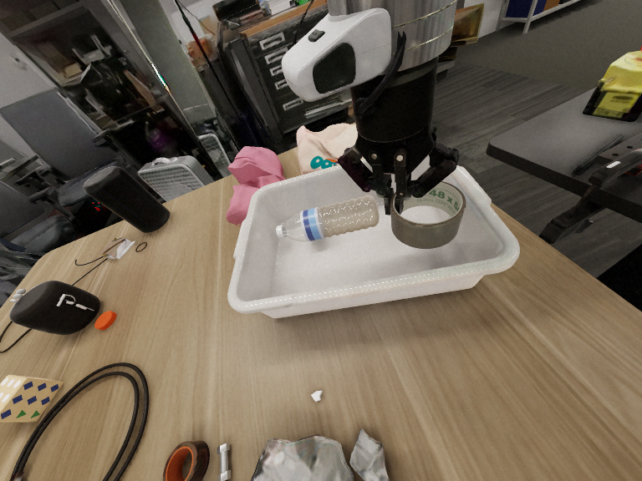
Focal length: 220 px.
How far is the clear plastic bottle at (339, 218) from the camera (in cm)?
41.1
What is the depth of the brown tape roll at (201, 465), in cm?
25.8
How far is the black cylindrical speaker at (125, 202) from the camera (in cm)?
56.6
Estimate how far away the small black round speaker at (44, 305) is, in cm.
44.4
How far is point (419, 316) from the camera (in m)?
0.309
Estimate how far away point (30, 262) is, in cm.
120.8
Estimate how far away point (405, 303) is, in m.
0.325
